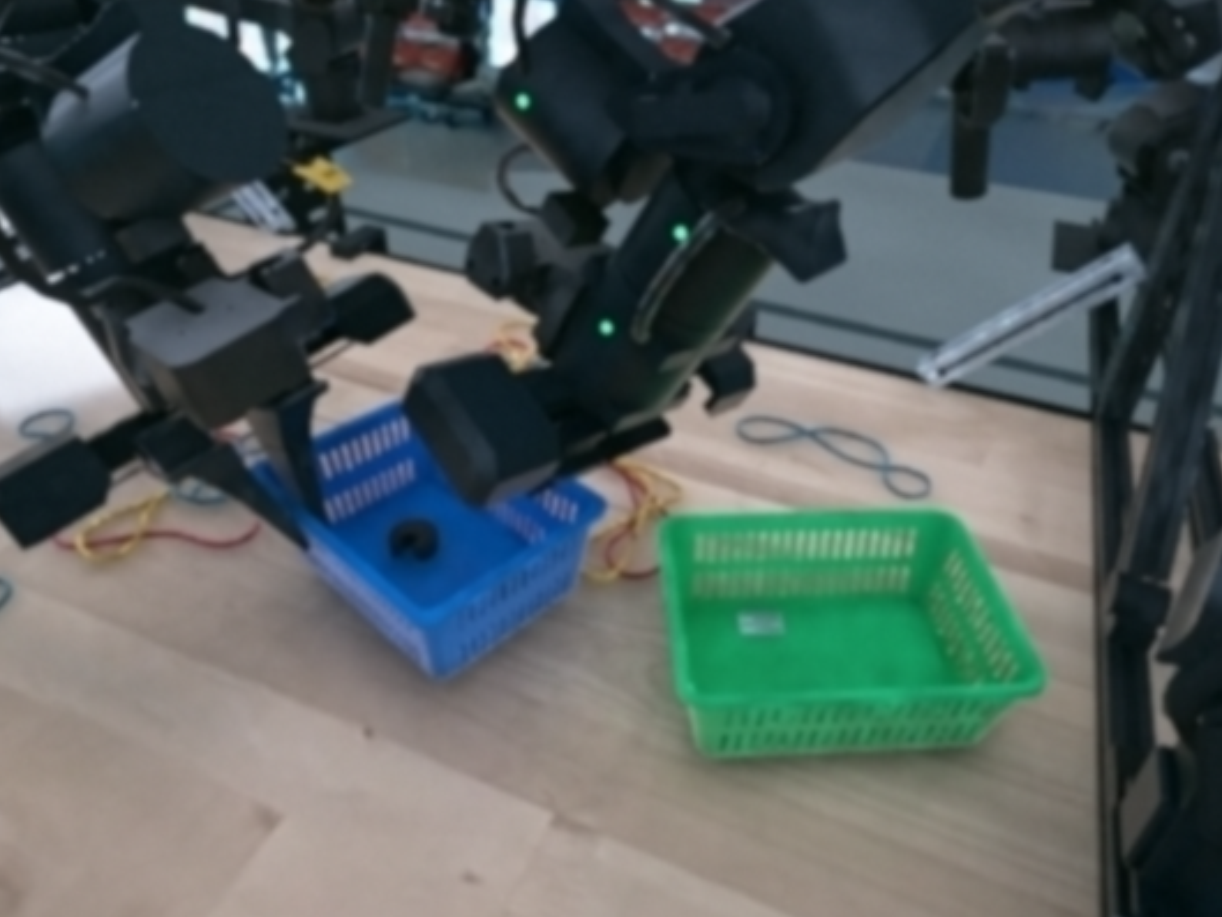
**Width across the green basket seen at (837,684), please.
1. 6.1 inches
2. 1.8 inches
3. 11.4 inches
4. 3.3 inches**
1. 6.1 inches

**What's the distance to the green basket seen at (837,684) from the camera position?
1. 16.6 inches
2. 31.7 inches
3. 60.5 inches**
1. 16.6 inches

